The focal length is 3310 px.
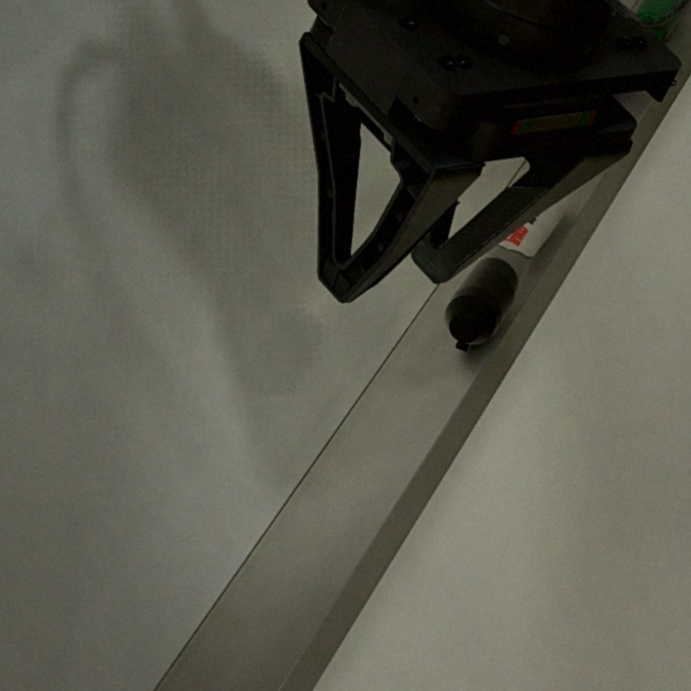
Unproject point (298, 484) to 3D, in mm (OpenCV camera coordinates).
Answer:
(-15, 45, 1057)

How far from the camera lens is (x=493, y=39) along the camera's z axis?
0.947m

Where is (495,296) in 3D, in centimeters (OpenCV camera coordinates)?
(5.1, -1.7, 112.0)

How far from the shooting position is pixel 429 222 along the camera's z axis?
38.40 inches

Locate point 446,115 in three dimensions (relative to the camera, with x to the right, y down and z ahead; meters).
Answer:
(0.028, -0.065, 0.930)

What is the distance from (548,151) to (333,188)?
0.227 feet

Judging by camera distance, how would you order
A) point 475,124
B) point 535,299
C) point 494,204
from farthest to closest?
point 535,299
point 494,204
point 475,124

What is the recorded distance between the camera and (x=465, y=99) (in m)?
0.929

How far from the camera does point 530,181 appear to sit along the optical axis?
3.295ft

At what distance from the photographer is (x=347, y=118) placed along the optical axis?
0.990 m

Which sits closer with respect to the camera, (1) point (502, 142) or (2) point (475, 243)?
(1) point (502, 142)

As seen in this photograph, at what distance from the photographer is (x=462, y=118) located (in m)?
0.951

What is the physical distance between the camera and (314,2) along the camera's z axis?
3.143 ft

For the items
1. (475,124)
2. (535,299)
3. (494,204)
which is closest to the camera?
(475,124)

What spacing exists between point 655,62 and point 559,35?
5.0cm

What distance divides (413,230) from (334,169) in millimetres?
35

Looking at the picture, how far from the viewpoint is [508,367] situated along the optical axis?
1092 millimetres

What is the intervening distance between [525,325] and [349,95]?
169 millimetres

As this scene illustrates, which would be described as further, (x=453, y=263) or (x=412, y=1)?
(x=453, y=263)

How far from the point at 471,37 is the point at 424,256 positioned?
0.109 metres

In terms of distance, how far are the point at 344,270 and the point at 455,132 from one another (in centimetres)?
7.5

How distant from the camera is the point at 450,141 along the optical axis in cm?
95.6

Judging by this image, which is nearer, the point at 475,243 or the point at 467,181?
the point at 467,181
